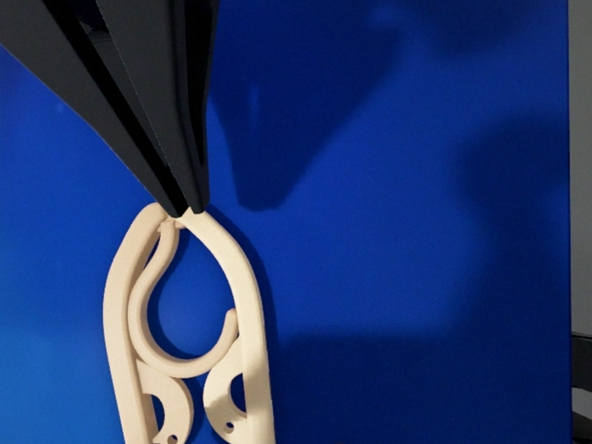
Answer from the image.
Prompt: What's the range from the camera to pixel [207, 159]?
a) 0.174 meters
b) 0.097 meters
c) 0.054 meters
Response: b)

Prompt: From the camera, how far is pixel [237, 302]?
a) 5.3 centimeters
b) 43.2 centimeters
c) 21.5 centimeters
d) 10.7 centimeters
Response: d)

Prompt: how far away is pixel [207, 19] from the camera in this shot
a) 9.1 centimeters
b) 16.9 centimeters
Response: a)

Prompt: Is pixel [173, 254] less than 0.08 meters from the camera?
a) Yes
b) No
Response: b)

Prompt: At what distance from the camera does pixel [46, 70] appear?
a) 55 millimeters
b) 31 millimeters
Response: a)

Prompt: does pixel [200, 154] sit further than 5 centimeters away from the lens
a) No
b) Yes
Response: b)

